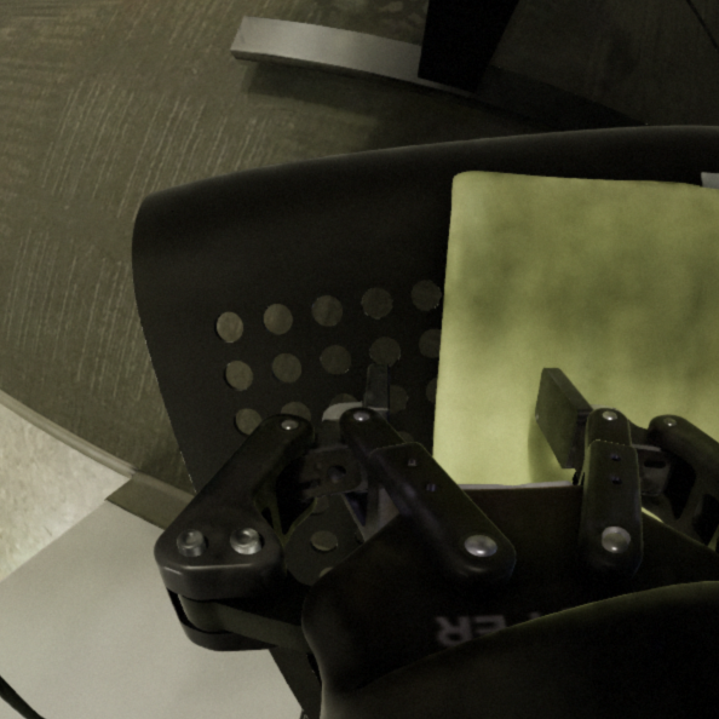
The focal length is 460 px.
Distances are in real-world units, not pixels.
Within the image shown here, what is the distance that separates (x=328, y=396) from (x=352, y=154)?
130mm

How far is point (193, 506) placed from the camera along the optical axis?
3.36 inches

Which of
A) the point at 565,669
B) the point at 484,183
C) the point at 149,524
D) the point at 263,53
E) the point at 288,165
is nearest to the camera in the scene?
the point at 565,669

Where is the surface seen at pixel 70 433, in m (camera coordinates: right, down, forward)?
(-0.503, 0.139, 0.698)

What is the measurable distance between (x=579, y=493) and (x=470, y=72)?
501 mm

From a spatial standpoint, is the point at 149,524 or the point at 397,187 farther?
the point at 149,524

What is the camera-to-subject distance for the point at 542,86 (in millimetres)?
485

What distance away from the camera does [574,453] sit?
0.132 metres

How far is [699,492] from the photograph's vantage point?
96 mm

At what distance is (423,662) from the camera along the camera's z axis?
43 millimetres

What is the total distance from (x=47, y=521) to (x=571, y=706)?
998mm

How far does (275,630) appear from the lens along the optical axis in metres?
0.073

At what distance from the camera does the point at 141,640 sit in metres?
0.394

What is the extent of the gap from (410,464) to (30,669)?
0.458m

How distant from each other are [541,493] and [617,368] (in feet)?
0.397

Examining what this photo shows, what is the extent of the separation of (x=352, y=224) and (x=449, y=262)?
4.8 centimetres

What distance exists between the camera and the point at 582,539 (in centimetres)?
7.3

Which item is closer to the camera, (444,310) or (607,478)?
(607,478)

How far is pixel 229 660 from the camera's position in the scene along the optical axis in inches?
16.52

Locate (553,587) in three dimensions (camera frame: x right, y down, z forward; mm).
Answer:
(33, 40, 69)

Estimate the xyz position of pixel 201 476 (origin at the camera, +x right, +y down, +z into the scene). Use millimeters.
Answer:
(-76, 57, 211)

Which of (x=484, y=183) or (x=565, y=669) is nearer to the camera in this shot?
(x=565, y=669)

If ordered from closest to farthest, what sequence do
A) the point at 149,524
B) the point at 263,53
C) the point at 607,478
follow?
1. the point at 607,478
2. the point at 263,53
3. the point at 149,524
